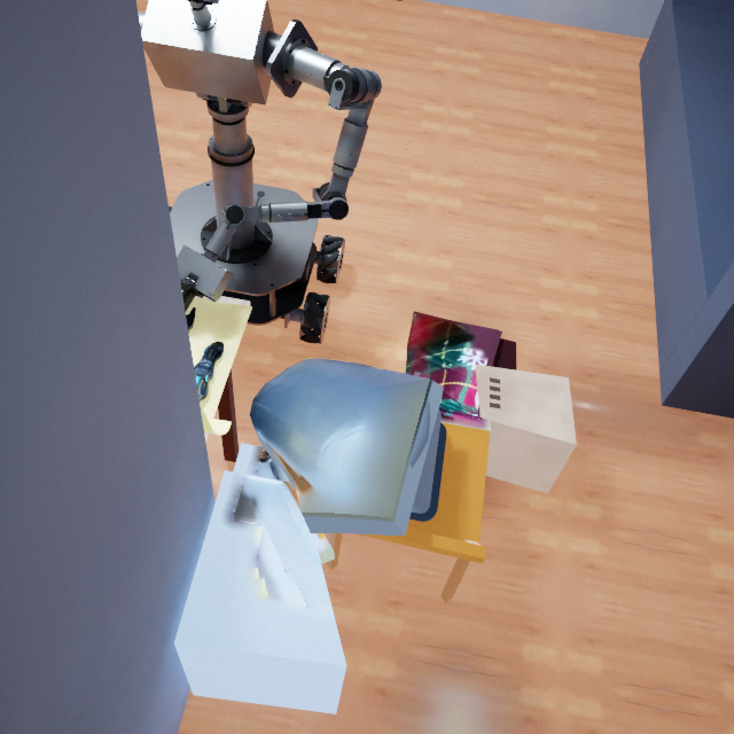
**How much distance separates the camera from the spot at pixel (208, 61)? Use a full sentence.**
The scene depth at the spot at pixel (208, 61) is 2.02 m.

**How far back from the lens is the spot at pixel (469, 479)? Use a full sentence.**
The camera is separated from the spot at pixel (469, 479) by 2.25 m.

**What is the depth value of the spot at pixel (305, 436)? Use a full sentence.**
In camera coordinates, the spot at pixel (305, 436) has a depth of 1.96 m.

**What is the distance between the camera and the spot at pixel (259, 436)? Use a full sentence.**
In camera coordinates, the spot at pixel (259, 436) has a depth of 2.06 m.

